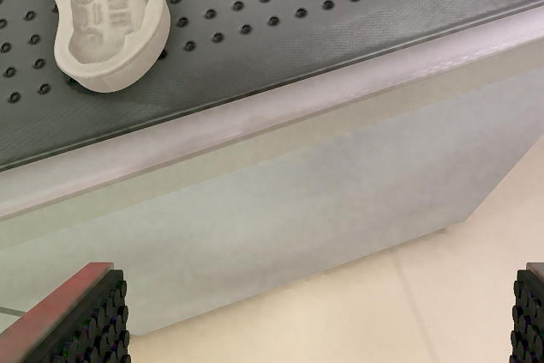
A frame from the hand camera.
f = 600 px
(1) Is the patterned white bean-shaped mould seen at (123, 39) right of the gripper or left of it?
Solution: It's left for the patterned white bean-shaped mould seen at (123, 39).
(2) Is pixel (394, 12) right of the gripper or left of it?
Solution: It's right for pixel (394, 12).
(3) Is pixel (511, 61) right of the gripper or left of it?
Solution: It's right for pixel (511, 61).
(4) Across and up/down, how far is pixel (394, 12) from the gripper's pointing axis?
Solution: Aligning the claw with pixel (394, 12) in the gripper's own frame takes 3.5 centimetres to the right and 6.7 centimetres up.
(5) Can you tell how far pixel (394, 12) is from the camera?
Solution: Depth: 26.8 centimetres.
